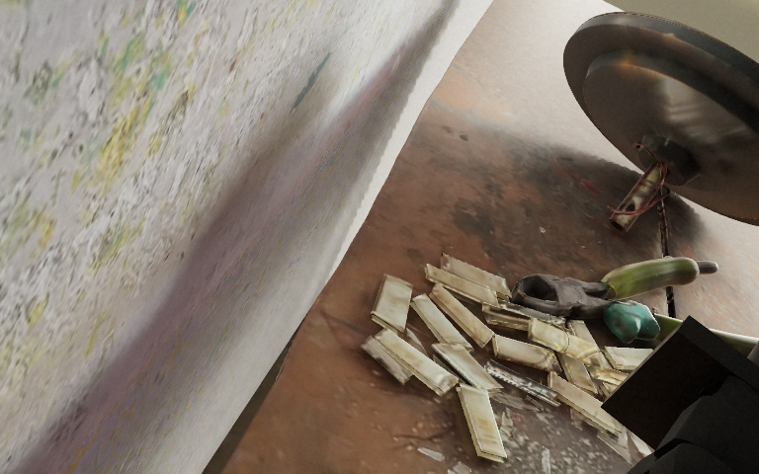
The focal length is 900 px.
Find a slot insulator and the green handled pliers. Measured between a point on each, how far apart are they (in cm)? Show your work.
Slot insulator: at (466, 316), depth ≈ 44.8 cm
Green handled pliers: at (632, 327), depth ≈ 48.5 cm
Gap in the image plane ≈ 9.3 cm
Depth gap = 48.5 - 44.8 = 3.7 cm
Straight-line distance = √(gap in the image plane² + depth gap²) = √(9.3² + 3.7²) = 10.0 cm
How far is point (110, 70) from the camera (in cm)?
24.9
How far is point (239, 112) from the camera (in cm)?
39.9
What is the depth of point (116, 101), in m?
0.263
